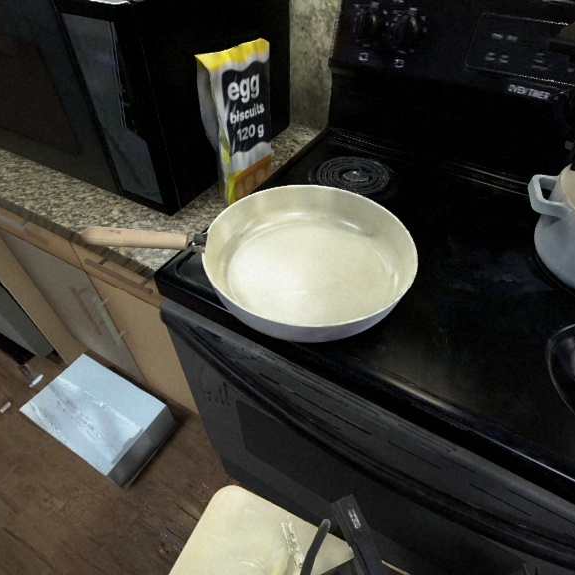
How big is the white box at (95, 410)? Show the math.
Real size ≈ 42.1 cm
Endpoints: (54, 379), (153, 454)
Size in the image = √((153 - 54)² + (454 - 379)²) = 124 px
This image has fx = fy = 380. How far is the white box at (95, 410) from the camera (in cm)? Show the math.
Distance from the camera = focal length × real size / size in the image = 380 × 42.1 / 124 = 129.0 cm
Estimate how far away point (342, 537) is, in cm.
37.2
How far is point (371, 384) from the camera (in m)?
0.438
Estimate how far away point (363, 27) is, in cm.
69.3
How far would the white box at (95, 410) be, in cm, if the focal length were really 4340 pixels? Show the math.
Distance from the camera = focal length × real size / size in the image = 4340 × 42.1 / 124 = 1473.5 cm
